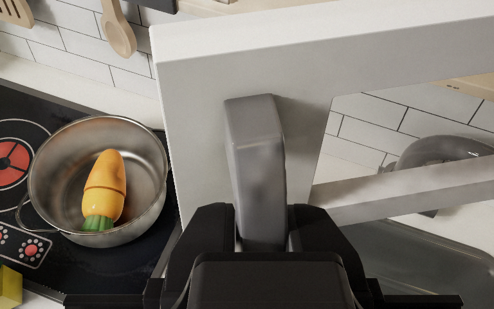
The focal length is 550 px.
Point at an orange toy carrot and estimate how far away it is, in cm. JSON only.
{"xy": [109, 206], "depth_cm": 48.4}
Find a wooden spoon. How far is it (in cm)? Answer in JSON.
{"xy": [117, 33], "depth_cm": 49.1}
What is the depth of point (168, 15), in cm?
47.4
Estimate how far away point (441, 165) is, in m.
0.224
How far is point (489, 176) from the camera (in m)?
0.222
